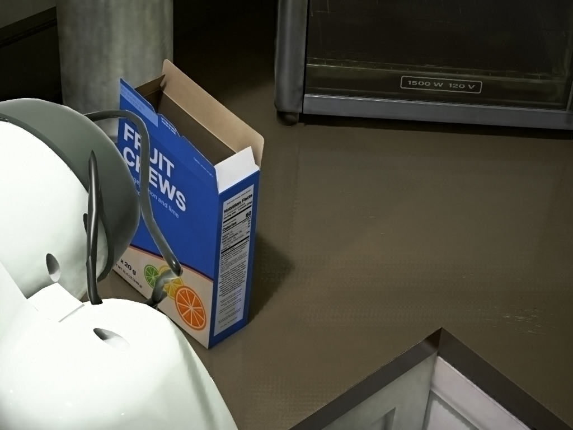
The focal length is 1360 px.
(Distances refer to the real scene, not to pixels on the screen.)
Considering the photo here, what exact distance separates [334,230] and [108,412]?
1.011 meters

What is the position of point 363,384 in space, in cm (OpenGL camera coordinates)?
(8.1, -17.8, -142.6)

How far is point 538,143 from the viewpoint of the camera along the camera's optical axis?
173.7 cm

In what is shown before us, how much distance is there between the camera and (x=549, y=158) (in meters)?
1.715

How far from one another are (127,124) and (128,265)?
0.179m

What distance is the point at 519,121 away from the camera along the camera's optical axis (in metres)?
1.709

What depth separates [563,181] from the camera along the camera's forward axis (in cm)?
168.2

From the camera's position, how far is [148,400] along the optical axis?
59.7 centimetres

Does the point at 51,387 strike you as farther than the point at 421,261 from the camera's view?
No

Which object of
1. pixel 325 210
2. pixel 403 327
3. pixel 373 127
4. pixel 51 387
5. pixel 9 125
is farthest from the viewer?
pixel 373 127

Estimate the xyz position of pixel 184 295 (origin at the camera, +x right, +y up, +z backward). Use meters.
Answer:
(-0.108, -0.085, -1.431)

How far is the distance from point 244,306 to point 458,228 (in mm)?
308

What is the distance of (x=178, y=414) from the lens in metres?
0.608

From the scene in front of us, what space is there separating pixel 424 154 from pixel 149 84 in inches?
17.71

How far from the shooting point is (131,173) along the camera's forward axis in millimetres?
1415

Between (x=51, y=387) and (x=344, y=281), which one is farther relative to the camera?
(x=344, y=281)

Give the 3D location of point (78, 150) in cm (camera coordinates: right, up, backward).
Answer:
(-10.2, 3.2, -66.3)

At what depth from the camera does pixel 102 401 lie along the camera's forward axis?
0.591 m

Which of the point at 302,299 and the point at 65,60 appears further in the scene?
the point at 65,60

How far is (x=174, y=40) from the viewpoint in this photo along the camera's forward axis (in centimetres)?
186.2

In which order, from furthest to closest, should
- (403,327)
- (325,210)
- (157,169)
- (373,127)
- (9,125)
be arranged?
(373,127), (325,210), (403,327), (157,169), (9,125)

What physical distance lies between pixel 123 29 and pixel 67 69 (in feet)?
0.347

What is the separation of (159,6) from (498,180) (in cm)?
46.7
